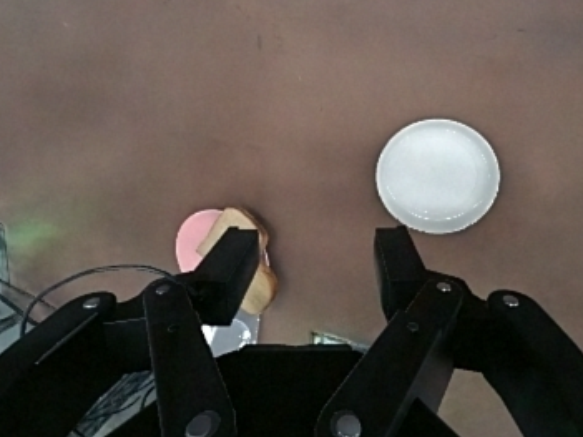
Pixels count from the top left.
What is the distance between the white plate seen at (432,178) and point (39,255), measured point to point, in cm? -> roughly 95.9 centimetres
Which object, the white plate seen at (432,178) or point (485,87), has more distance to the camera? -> That's the white plate seen at (432,178).
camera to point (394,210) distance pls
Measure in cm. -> Roughly 52.2 centimetres.
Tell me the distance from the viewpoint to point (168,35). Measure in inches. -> I'd estimate 22.6 inches.
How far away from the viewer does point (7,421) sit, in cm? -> Point (7,421) sits about 8.9 centimetres away.
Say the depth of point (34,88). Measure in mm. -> About 745 millimetres.
